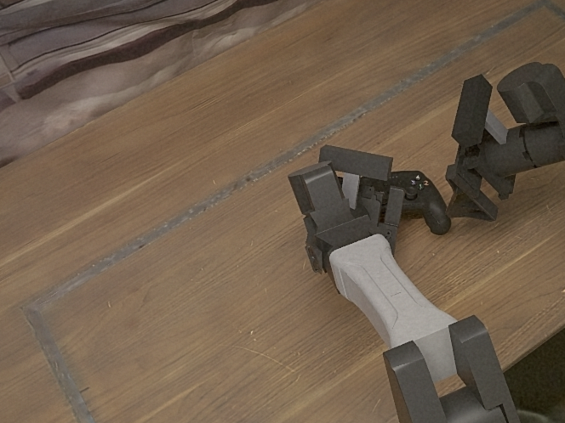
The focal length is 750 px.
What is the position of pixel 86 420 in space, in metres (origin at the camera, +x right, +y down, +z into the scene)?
(-0.260, 0.277, 1.010)

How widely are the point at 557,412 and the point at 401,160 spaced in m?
0.969

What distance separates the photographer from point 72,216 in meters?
1.196

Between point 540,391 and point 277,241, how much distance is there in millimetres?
1043

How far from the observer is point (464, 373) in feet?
2.186

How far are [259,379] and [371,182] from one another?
12.97 inches

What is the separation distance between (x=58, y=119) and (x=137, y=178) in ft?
0.663

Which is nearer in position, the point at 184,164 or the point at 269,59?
the point at 184,164

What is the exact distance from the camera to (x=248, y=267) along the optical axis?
111.6 centimetres

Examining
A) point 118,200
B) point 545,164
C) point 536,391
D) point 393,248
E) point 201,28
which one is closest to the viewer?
point 545,164

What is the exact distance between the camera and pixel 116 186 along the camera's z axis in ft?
4.006

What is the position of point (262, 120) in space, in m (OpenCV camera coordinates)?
(-0.034, -0.154, 1.272)

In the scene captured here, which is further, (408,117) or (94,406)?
(408,117)

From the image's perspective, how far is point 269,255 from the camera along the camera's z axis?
3.690 ft

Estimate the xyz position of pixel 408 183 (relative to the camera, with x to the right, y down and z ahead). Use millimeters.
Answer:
(188, -41, 1118)

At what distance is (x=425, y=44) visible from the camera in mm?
1336

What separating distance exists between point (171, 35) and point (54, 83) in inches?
8.20

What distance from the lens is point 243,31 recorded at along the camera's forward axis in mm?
1372

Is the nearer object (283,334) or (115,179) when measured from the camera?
(283,334)

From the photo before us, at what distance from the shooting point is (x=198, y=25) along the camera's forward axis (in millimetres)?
1279

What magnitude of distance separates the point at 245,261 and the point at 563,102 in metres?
0.505

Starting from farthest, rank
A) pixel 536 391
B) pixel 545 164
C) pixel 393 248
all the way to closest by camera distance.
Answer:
pixel 536 391
pixel 393 248
pixel 545 164

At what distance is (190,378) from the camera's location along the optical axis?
1.029 meters
